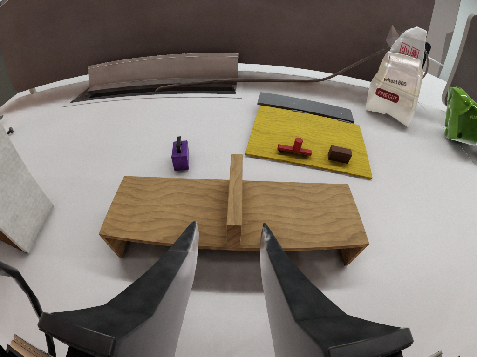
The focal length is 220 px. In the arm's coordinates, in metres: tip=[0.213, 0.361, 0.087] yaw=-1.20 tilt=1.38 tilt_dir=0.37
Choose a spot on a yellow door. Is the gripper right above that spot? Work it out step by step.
Yellow door: pixel (332, 142)
Where the gripper would land: (229, 274)
Gap right in the image ≈ 0.125 m
Gap up in the image ≈ 0.163 m
Image right, in the arm's axes = (cos(yaw), sin(yaw)) = (cos(-1.20), sin(-1.20)) = (0.362, -0.932)
Image up, in the arm's axes = (-sin(yaw), cos(yaw)) = (0.932, 0.362)
Move = gap right * image right + gap up * image up = 0.125 * (0.362, -0.932) + 0.163 * (0.932, 0.362) = (0.197, -0.057) m
New position = tip + move = (0.213, 0.361) + (0.197, -0.057) = (0.410, 0.304) m
Length of the move = sqrt(0.197^2 + (-0.057)^2) = 0.205 m
Lined up (within 0.02 m)? 0.205 >= 0.02, so no
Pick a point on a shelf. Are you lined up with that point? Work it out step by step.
Shelf: pixel (170, 214)
Where the gripper would land: (229, 274)
Gap right in the image ≈ -0.042 m
Gap up in the image ≈ 0.027 m
Image right, in the arm's axes = (cos(yaw), sin(yaw)) = (cos(-1.20), sin(-1.20)) = (0.362, -0.932)
Image up, in the arm's axes = (-sin(yaw), cos(yaw)) = (0.932, 0.362)
Move = gap right * image right + gap up * image up = -0.042 * (0.362, -0.932) + 0.027 * (0.932, 0.362) = (0.010, 0.049) m
New position = tip + move = (0.213, 0.361) + (0.010, 0.049) = (0.223, 0.410) m
Length of the move = sqrt(0.010^2 + 0.049^2) = 0.050 m
Lined up (within 0.02 m)? 0.050 >= 0.02, so no
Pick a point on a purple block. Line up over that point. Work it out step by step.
Purple block: pixel (183, 150)
Where the gripper would land: (229, 274)
Gap right in the image ≈ -0.052 m
Gap up in the image ≈ 0.119 m
Image right, in the arm's axes = (cos(yaw), sin(yaw)) = (cos(-1.20), sin(-1.20)) = (0.362, -0.932)
Image up, in the arm's axes = (-sin(yaw), cos(yaw)) = (0.932, 0.362)
Move = gap right * image right + gap up * image up = -0.052 * (0.362, -0.932) + 0.119 * (0.932, 0.362) = (0.092, 0.092) m
New position = tip + move = (0.213, 0.361) + (0.092, 0.092) = (0.305, 0.453) m
Length of the move = sqrt(0.092^2 + 0.092^2) = 0.130 m
Lined up before moving (within 0.02 m)? 0.130 >= 0.02, so no
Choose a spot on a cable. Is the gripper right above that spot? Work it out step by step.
Cable: pixel (199, 82)
Where the gripper would land: (229, 274)
Gap right in the image ≈ -0.074 m
Gap up in the image ≈ 0.351 m
Image right, in the arm's axes = (cos(yaw), sin(yaw)) = (cos(-1.20), sin(-1.20)) = (0.362, -0.932)
Image up, in the arm's axes = (-sin(yaw), cos(yaw)) = (0.932, 0.362)
Move = gap right * image right + gap up * image up = -0.074 * (0.362, -0.932) + 0.351 * (0.932, 0.362) = (0.300, 0.196) m
New position = tip + move = (0.213, 0.361) + (0.300, 0.196) = (0.513, 0.557) m
Length of the move = sqrt(0.300^2 + 0.196^2) = 0.358 m
Lined up (within 0.02 m)? 0.358 >= 0.02, so no
